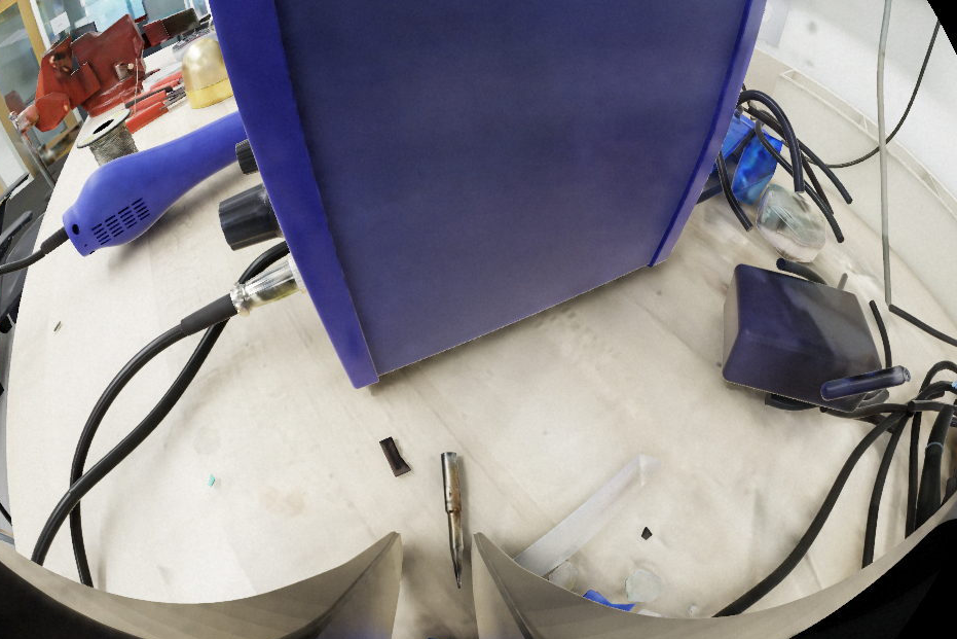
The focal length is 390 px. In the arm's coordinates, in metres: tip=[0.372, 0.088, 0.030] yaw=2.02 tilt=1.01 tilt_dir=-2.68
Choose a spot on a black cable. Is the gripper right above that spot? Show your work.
Black cable: pixel (156, 414)
Spot straight below the gripper: (437, 542)
Offset right in the image ≈ -0.106 m
Offset up in the image ≈ 0.031 m
Image right, in the arm's axes = (cos(yaw), sin(yaw)) = (cos(2.02), sin(2.02)) = (-0.434, 0.901)
Image up, in the arm's axes = (-sin(yaw), cos(yaw)) = (-0.901, -0.434)
Move = offset right × image right + offset up × image up = -0.106 × (-0.434, 0.901) + 0.031 × (-0.901, -0.434) = (0.018, -0.109) m
Goal = tip + move = (0.372, 0.088) + (0.018, -0.109) = (0.390, -0.021) m
Length of the move = √(0.018² + (-0.109)²) = 0.110 m
Lined up (within 0.02 m)? 0.110 ≥ 0.02, so no
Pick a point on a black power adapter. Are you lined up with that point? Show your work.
Black power adapter: pixel (773, 344)
Spot straight below the gripper: (437, 542)
Offset right in the image ≈ 0.117 m
Offset up in the image ≈ 0.046 m
Image right, in the arm's axes = (cos(yaw), sin(yaw)) = (cos(2.02), sin(2.02)) = (-0.434, 0.901)
Image up, in the arm's axes = (-sin(yaw), cos(yaw)) = (-0.901, -0.434)
Move = offset right × image right + offset up × image up = 0.117 × (-0.434, 0.901) + 0.046 × (-0.901, -0.434) = (-0.092, 0.085) m
Goal = tip + move = (0.372, 0.088) + (-0.092, 0.085) = (0.280, 0.173) m
Length of the move = √((-0.092)² + 0.085²) = 0.125 m
Lined up (within 0.02 m)? 0.125 ≥ 0.02, so no
